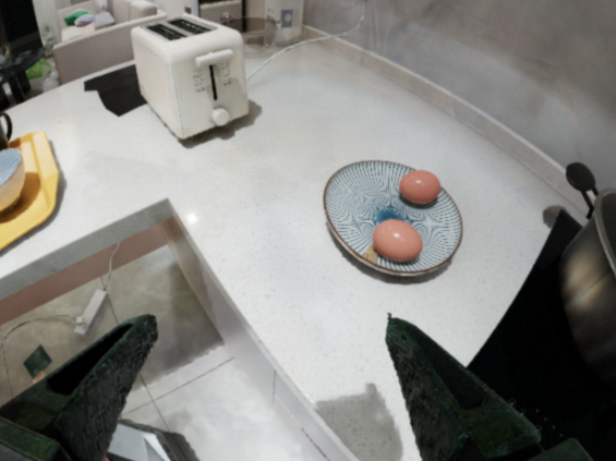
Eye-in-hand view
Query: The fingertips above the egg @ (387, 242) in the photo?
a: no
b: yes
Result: a
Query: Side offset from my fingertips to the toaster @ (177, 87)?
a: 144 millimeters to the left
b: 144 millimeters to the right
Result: a
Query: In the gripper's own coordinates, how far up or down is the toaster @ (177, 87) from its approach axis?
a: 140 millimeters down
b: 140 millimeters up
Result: b
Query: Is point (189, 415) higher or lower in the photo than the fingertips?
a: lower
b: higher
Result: a
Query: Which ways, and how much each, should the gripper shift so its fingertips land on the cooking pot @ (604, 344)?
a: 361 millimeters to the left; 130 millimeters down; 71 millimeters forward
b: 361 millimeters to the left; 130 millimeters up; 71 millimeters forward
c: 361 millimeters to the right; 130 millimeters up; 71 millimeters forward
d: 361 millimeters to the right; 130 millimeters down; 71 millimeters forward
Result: d
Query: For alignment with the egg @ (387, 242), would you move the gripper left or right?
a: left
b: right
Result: b
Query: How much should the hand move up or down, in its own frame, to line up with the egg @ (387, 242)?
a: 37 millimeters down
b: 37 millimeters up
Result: a
